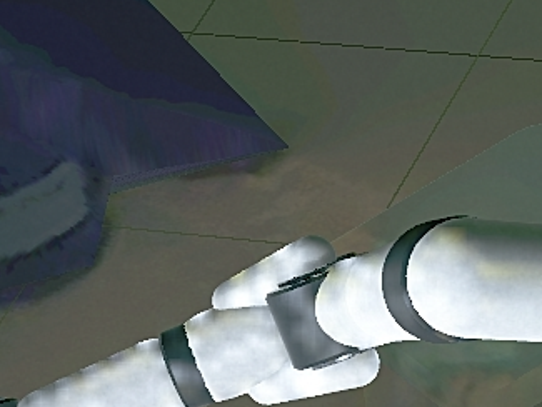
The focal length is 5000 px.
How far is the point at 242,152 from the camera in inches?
226.25

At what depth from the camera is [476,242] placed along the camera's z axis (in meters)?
3.442

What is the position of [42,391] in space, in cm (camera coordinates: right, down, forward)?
(-17.2, 14.1, 376.5)

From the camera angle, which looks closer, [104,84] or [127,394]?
[127,394]

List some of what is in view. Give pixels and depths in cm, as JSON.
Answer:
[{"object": "stool", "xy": [447, 374], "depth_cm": 470.4}]

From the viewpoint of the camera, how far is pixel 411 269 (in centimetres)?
346.3

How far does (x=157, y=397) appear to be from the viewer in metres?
3.742

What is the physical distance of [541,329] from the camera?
3.465 meters

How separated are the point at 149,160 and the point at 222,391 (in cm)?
203.3

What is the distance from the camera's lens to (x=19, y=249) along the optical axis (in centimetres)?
567.3

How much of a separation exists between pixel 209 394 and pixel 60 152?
6.687 ft

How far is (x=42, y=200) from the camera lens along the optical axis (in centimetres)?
570.1

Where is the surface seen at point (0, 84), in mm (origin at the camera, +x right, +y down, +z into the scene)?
(-310, -137, 5738)

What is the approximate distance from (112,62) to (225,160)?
0.174m

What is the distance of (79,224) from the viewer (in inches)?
224.52

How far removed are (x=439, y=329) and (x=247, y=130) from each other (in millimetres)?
2281
